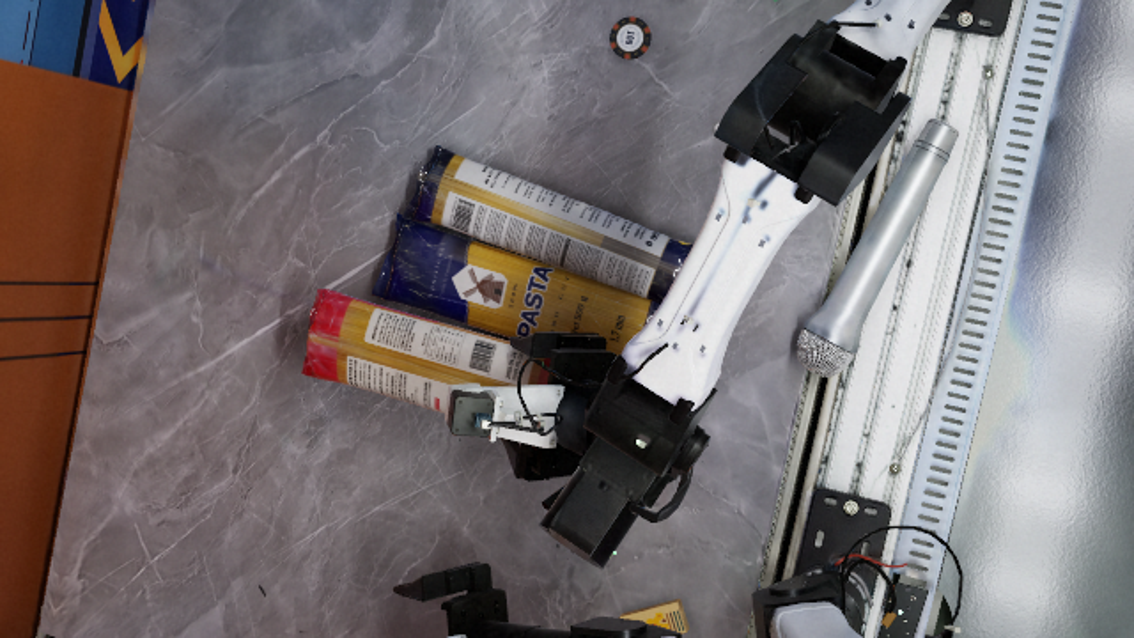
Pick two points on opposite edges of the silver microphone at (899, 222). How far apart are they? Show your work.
True span ~ 23.8 cm
Edges: (810, 371), (956, 129)
Span in the image = sqrt((956 - 810)**2 + (371 - 129)**2) = 283 px
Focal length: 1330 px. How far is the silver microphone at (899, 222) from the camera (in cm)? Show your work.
Distance = focal length * true span / span in the image = 1330 * 23.8 / 283 = 111.9 cm
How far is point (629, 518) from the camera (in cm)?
99.3
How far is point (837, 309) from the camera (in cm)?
113.7
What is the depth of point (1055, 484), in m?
1.132
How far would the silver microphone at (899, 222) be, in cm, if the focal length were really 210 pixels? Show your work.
Distance = focal length * true span / span in the image = 210 * 23.8 / 283 = 17.7 cm
